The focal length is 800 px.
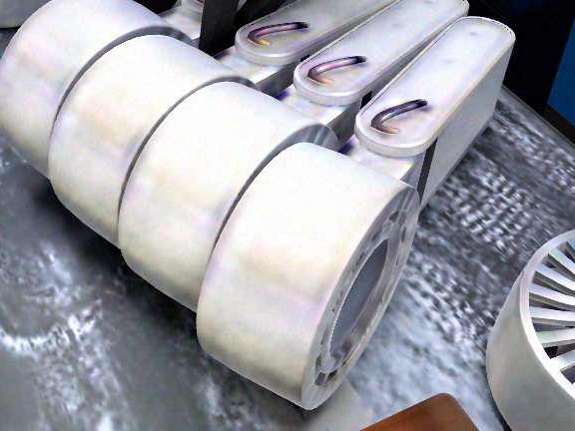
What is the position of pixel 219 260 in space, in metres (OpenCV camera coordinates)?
(-0.017, 0.011, 0.196)

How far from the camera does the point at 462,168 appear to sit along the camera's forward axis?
304 millimetres

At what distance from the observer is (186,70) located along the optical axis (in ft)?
0.759

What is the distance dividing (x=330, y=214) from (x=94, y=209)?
0.079 m

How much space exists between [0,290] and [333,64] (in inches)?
5.20

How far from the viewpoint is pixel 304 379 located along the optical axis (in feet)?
0.643

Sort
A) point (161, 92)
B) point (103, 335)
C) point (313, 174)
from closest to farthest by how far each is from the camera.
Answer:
point (313, 174), point (161, 92), point (103, 335)

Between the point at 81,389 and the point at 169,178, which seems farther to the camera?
the point at 81,389

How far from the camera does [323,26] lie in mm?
290

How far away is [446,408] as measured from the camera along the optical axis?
168 millimetres

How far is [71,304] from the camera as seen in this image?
0.831 ft

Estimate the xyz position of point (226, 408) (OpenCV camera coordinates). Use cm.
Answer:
(-1.8, 5.5, 22.9)

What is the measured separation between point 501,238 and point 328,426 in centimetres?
9.7

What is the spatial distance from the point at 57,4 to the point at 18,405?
0.125 m

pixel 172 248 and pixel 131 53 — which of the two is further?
pixel 131 53

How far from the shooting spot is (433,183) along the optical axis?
0.900 feet

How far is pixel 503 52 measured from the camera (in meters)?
0.288

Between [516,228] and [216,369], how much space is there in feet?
0.388

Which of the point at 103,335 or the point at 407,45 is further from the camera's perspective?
the point at 407,45

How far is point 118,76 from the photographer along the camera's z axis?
230 mm

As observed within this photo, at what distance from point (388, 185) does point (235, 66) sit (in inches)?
3.60

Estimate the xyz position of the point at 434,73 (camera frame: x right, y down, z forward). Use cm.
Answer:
(5.0, -4.9, 27.4)

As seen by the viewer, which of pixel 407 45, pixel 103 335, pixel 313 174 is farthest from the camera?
pixel 407 45
